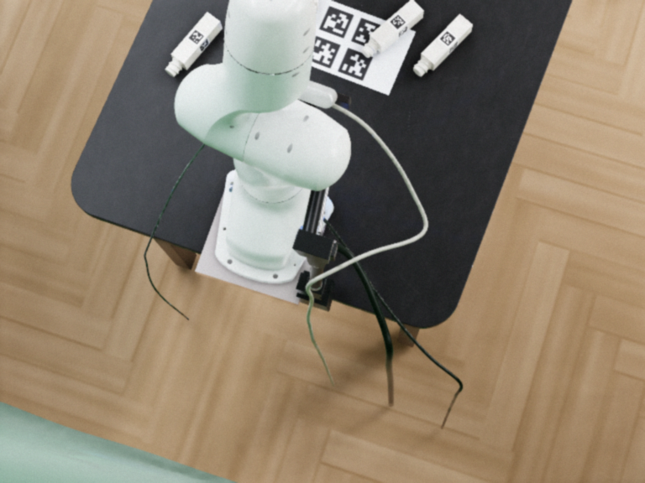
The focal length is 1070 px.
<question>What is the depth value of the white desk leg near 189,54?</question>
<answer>1.85 meters</answer>
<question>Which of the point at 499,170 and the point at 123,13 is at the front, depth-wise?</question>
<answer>the point at 499,170</answer>
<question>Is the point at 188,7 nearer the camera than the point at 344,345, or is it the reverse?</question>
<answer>the point at 188,7</answer>
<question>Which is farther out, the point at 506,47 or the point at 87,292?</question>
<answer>the point at 87,292</answer>
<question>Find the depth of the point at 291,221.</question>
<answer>1.69 meters</answer>
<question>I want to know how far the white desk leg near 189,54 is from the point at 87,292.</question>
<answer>0.89 meters</answer>
